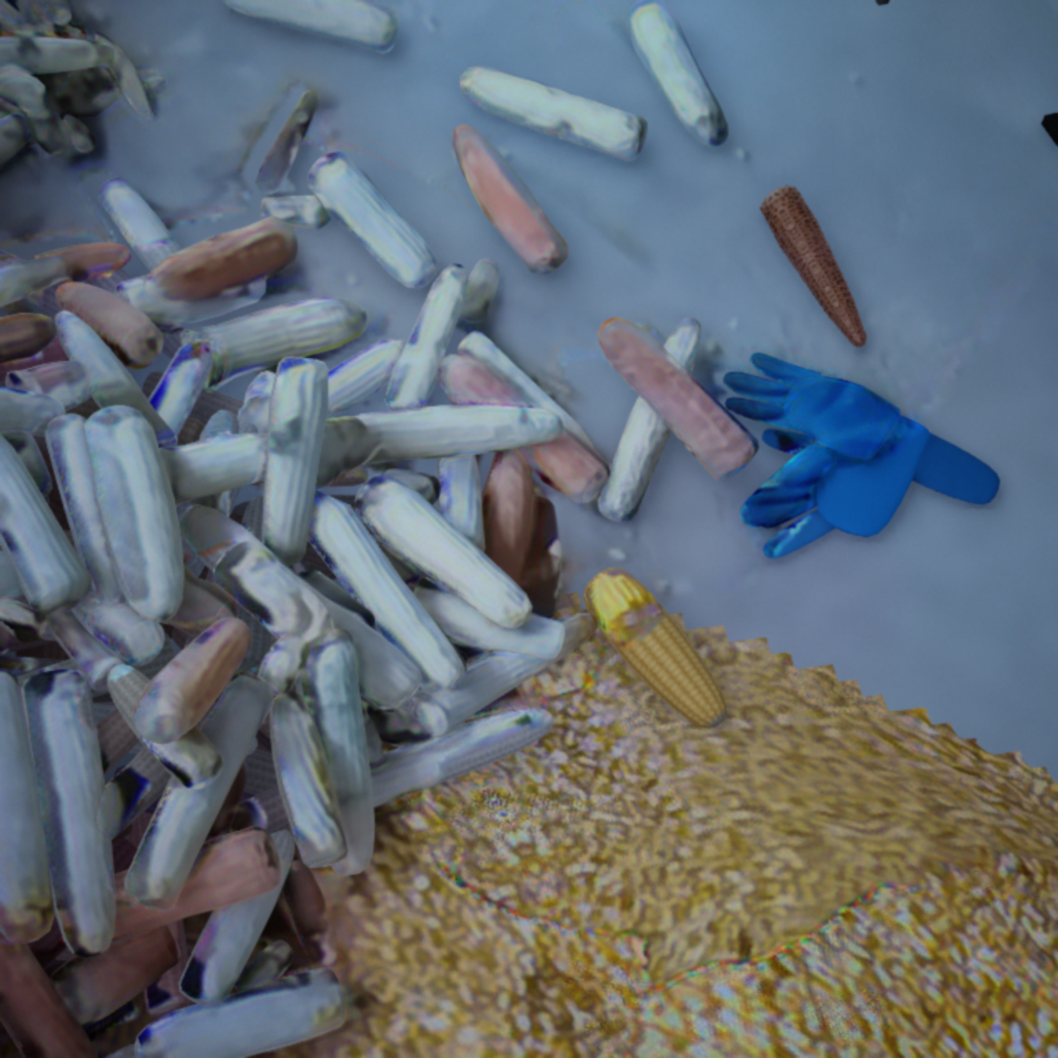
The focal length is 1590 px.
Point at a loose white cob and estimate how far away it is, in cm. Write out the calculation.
Position in the image: (700, 101)
Opposite edges: (655, 84), (696, 64)
Size in pixels = √((696 − 655)² + (84 − 64)²) = 46 px
True size ≈ 4.5 cm
Distance from the camera = focal length × true size / size in pixels = 1590 × 4.5 / 46 = 155.5 cm
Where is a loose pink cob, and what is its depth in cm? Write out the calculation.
Position in the image: (728, 459)
Opposite edges: (602, 325), (743, 466)
Size in pixels = √((743 − 602)² + (466 − 325)²) = 199 px
True size ≈ 17.4 cm
Distance from the camera = focal length × true size / size in pixels = 1590 × 17.4 / 199 = 139.0 cm
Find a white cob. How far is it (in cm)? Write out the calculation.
Position in the image: (411, 262)
Opposite edges: (316, 161), (432, 279)
Size in pixels = √((432 − 316)² + (279 − 161)²) = 165 px
True size ≈ 15.7 cm
Distance from the camera = focal length × true size / size in pixels = 1590 × 15.7 / 165 = 151.3 cm
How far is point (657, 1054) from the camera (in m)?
1.05
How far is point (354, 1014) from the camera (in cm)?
108.0
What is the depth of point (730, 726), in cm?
123.3
